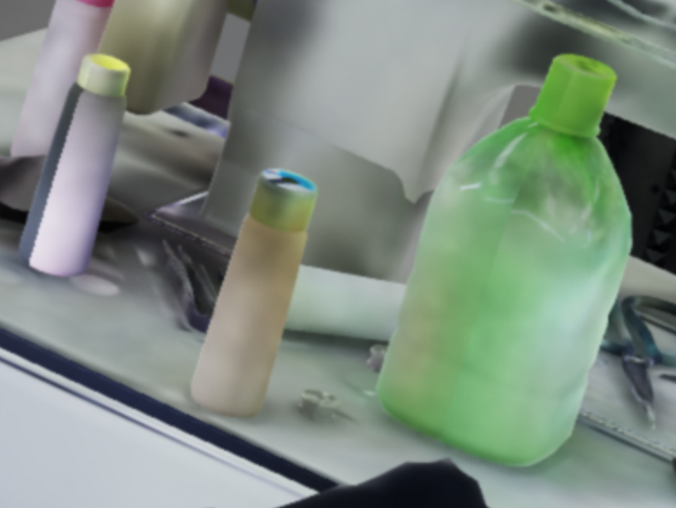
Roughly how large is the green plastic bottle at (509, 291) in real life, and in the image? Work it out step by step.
True size ≈ 17.1 cm
Edges: (461, 450), (559, 132)
Apparent size = √((559 - 461)² + (450 - 132)²) = 333 px
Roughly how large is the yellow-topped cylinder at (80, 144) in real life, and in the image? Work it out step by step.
True size ≈ 11.7 cm
Edges: (49, 272), (103, 55)
Apparent size = √((103 - 49)² + (272 - 55)²) = 224 px
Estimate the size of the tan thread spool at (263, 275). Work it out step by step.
True size ≈ 12.6 cm
Edges: (221, 413), (295, 173)
Apparent size = √((295 - 221)² + (413 - 173)²) = 251 px
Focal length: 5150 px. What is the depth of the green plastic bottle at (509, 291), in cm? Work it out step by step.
Depth = focal length · true size / apparent size = 5150 · 17.1 / 333 = 264.5 cm
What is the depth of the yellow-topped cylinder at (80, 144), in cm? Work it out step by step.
Depth = focal length · true size / apparent size = 5150 · 11.7 / 224 = 269.0 cm
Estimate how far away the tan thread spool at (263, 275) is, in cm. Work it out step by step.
Depth = focal length · true size / apparent size = 5150 · 12.6 / 251 = 258.5 cm
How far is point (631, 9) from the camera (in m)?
2.71
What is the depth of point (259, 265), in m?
2.56
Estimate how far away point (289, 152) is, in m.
2.82
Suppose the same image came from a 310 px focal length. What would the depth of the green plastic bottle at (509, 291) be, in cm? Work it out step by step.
Depth = focal length · true size / apparent size = 310 · 17.1 / 333 = 15.9 cm
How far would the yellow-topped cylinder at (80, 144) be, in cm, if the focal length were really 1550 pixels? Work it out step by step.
Depth = focal length · true size / apparent size = 1550 · 11.7 / 224 = 81.0 cm
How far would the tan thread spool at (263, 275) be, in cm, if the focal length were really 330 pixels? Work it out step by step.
Depth = focal length · true size / apparent size = 330 · 12.6 / 251 = 16.6 cm
